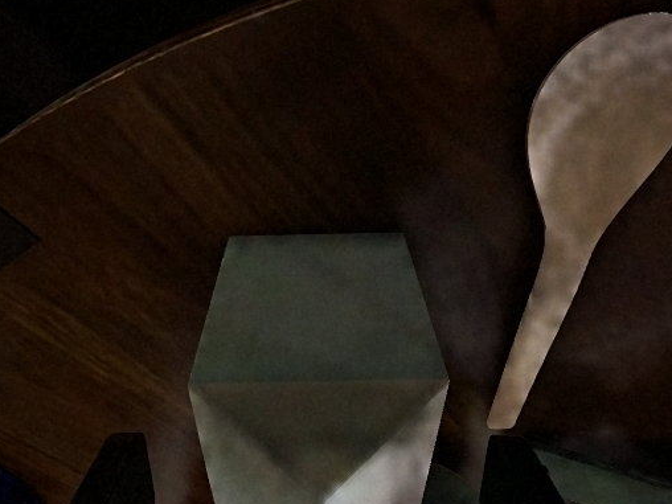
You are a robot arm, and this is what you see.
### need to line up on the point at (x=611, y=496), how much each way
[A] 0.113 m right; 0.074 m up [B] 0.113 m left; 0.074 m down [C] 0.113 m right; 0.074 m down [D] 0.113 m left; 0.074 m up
C

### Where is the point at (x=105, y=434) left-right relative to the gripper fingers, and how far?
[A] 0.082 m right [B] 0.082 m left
B

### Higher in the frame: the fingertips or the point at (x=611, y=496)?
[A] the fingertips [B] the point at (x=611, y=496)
A

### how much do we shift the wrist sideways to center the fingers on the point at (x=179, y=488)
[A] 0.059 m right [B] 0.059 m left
B

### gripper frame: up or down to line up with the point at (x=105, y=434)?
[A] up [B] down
B

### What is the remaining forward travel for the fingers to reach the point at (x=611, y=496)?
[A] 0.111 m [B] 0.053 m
B

